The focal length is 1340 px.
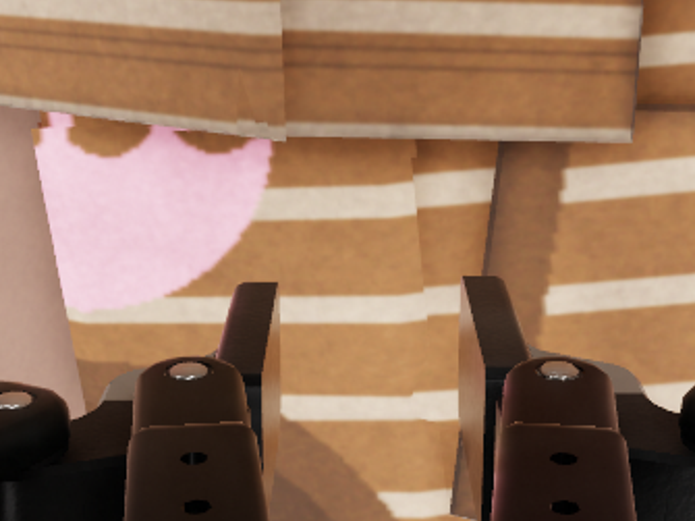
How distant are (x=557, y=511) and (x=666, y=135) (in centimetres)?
18.8

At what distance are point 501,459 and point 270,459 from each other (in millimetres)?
59

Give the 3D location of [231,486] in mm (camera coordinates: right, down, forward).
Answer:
(-10, 19, 113)

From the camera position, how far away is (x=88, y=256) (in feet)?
1.049

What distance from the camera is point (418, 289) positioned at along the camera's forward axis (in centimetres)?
30.4

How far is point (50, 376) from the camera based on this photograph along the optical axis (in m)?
0.358

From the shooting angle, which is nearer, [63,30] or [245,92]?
[245,92]

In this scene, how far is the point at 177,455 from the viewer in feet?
0.389

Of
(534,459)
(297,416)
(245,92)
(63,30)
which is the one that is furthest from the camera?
(297,416)

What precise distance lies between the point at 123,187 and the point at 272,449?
0.146 metres

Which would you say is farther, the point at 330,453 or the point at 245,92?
the point at 330,453

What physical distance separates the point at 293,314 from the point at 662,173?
0.090m

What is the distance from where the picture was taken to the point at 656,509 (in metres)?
0.142

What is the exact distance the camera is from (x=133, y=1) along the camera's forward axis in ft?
0.933

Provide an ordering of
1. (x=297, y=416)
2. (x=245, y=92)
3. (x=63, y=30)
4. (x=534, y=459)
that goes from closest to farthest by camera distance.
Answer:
(x=534, y=459) < (x=245, y=92) < (x=63, y=30) < (x=297, y=416)

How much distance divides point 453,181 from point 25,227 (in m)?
0.118

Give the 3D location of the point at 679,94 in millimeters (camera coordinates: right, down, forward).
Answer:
(72, -36, 288)

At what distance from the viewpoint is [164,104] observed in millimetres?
288

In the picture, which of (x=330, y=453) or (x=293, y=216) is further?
(x=330, y=453)

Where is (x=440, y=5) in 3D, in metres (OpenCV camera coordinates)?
(0.019, -0.052, 0.273)

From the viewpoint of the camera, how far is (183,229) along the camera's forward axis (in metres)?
0.311

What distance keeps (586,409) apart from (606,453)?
0.061ft

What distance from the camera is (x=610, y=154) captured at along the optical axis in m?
0.288
